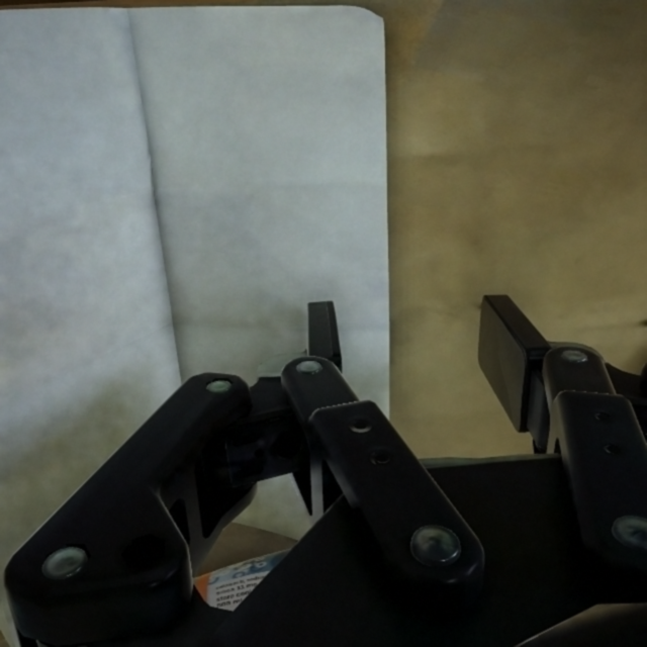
- Please determine how far apart the spot at pixel 327,107 and the spot at pixel 50,348 are. (in meters) Tell me briefly.
- Just about 0.098 m.
- How far into the scene is the spot at pixel 597,586, counting from the camera? (in meters) Tell me briefly.
- Its depth is about 0.079 m.
- need distance the spot at pixel 7,635 to the spot at pixel 94,379
(in meters) Tell me briefly.
- Roughly 0.080 m.
- Is the spot at pixel 50,348 located more distant from the camera compared to the spot at pixel 566,311? Write 1 for yes and 0 for no.
- 0
